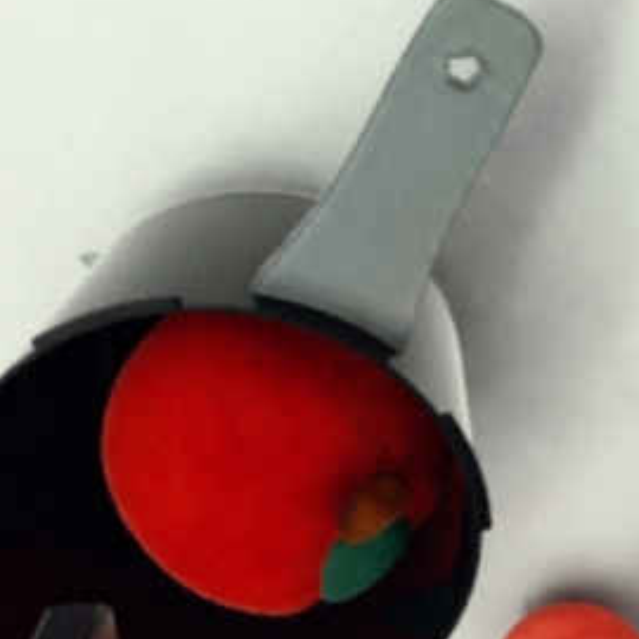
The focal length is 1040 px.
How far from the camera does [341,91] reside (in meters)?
0.271

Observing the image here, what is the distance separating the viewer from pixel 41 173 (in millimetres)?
296

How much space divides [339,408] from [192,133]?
0.306 ft

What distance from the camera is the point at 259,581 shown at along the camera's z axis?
244mm

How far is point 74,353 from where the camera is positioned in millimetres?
303

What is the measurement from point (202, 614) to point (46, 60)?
150 millimetres

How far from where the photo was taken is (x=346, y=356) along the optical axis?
0.776 feet

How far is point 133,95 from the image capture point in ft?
0.919

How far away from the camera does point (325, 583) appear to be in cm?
25.4

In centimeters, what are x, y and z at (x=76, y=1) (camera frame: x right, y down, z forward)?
(-6.1, -8.2, 26.9)

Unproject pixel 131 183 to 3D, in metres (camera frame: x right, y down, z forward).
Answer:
(-0.051, -0.038, 0.293)

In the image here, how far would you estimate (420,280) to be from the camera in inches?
8.26

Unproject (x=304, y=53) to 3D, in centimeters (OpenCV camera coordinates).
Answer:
(-0.4, -6.9, 26.7)

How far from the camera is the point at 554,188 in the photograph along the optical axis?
27.5 centimetres

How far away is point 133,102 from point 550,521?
179 millimetres
